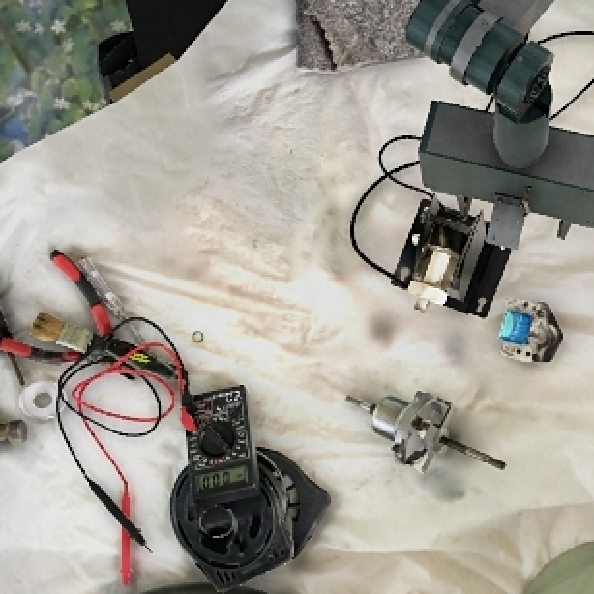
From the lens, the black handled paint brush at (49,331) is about 1.45 metres away.
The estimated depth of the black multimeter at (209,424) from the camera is 1.40 metres.
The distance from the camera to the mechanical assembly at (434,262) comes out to 1.24 metres.
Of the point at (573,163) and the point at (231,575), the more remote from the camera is the point at (231,575).
